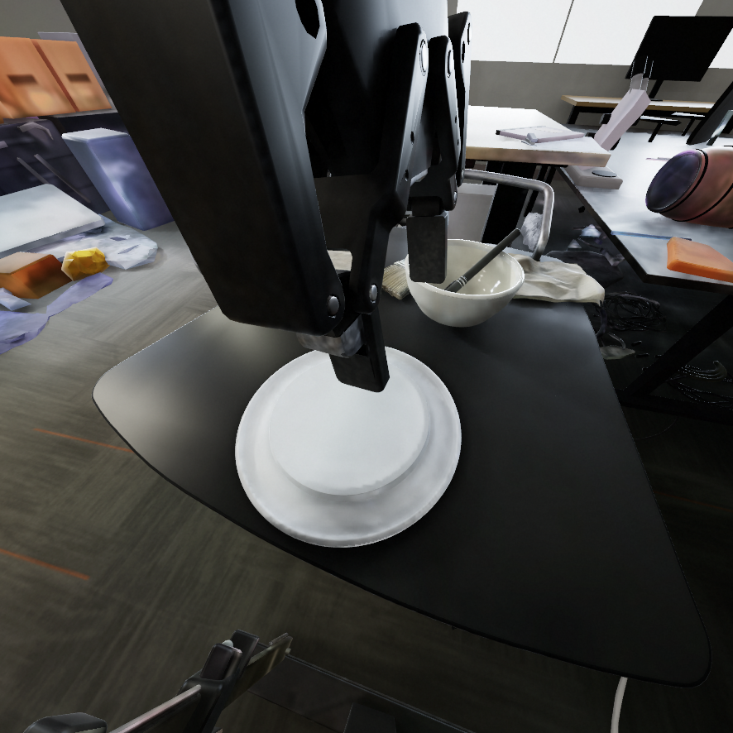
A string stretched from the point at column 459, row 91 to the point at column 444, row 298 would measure 6.4 inches.
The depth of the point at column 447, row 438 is 8.8 inches.
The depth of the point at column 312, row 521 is 7.5 inches.
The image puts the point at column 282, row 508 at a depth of 7.7 inches.
